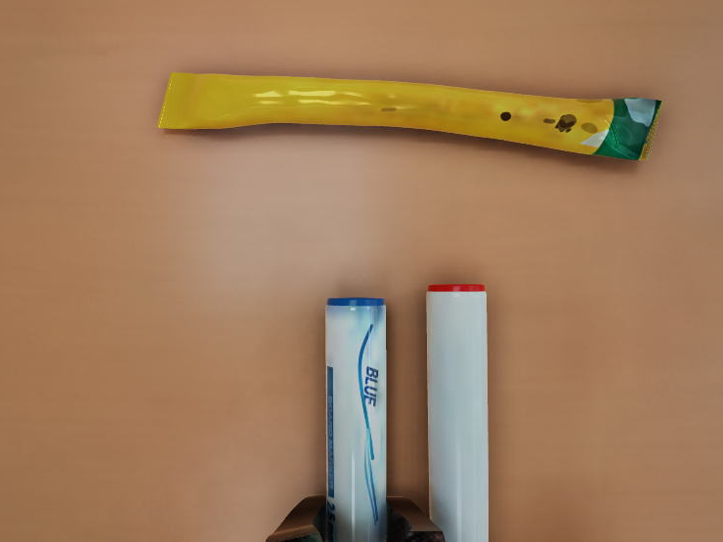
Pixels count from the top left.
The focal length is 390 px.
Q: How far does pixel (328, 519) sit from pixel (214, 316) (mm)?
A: 71 mm.
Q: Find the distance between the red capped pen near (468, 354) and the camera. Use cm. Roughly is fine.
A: 11 cm.
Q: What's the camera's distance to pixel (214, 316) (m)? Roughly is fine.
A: 0.13 m.
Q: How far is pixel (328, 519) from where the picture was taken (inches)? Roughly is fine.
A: 4 in.
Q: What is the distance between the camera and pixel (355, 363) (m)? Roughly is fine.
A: 0.11 m.
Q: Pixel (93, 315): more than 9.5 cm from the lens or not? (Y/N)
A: Y.
